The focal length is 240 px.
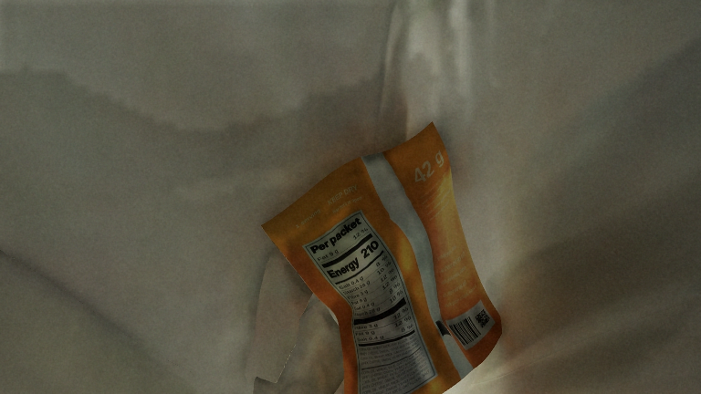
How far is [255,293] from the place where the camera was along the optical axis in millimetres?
215

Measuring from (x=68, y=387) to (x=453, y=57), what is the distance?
32.5cm

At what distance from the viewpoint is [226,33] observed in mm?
132

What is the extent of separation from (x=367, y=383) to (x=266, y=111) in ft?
0.619

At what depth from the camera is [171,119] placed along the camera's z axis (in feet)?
0.451

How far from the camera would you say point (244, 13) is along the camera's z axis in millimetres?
132

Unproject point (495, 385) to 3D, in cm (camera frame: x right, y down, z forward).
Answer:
(9.2, 12.0, 15.4)

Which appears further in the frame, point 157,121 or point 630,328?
point 157,121

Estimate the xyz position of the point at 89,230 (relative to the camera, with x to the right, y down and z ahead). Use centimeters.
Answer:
(-15.6, 2.0, 14.4)

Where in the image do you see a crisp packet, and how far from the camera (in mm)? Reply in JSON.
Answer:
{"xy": [387, 254], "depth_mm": 155}

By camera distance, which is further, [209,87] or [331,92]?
[331,92]

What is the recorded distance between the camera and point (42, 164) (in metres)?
0.124

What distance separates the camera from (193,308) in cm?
19.2

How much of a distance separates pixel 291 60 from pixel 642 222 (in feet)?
0.613

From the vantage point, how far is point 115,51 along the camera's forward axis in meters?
0.119

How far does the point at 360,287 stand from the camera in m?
0.176

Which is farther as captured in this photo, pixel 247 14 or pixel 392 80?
pixel 392 80

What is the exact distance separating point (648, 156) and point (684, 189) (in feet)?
0.055
